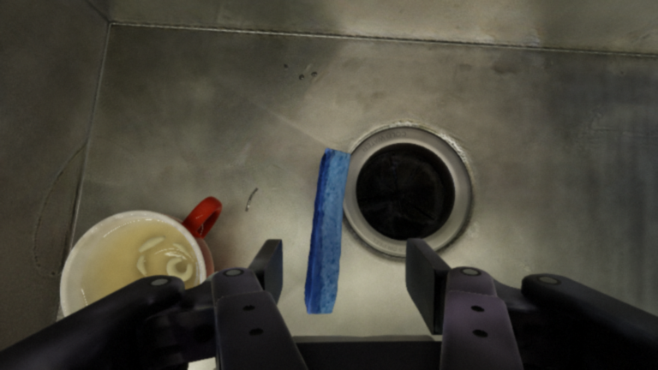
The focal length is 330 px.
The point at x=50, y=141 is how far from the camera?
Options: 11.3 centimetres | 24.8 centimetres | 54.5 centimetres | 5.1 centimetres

24.8 centimetres

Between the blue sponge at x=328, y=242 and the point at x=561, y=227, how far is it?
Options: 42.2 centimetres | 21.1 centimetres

21.1 centimetres

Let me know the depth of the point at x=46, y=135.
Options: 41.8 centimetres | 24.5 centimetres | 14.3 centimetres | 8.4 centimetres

24.5 centimetres

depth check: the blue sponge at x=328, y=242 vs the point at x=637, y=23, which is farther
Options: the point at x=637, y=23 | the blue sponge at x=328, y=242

the point at x=637, y=23

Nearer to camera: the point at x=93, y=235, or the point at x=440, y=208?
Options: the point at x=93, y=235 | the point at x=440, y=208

the point at x=93, y=235

